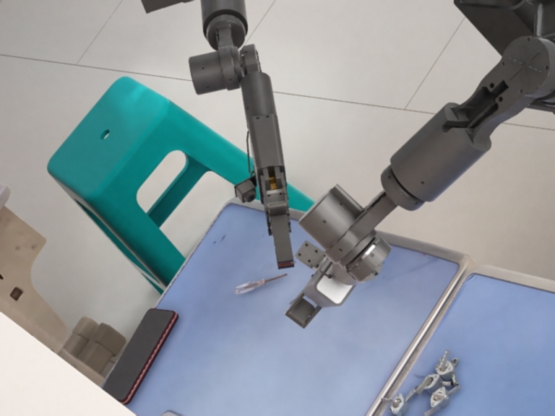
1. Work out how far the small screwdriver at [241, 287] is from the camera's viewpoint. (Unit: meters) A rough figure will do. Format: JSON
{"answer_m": 2.7}
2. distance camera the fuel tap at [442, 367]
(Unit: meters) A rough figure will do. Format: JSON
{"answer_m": 2.2}
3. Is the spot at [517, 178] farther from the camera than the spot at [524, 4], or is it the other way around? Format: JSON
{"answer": "spot at [517, 178]"}
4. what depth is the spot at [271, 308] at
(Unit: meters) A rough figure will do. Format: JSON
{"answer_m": 2.6}
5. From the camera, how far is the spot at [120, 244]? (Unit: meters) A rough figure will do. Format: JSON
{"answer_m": 4.1}
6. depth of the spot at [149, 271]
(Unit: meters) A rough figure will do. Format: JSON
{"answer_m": 4.1}
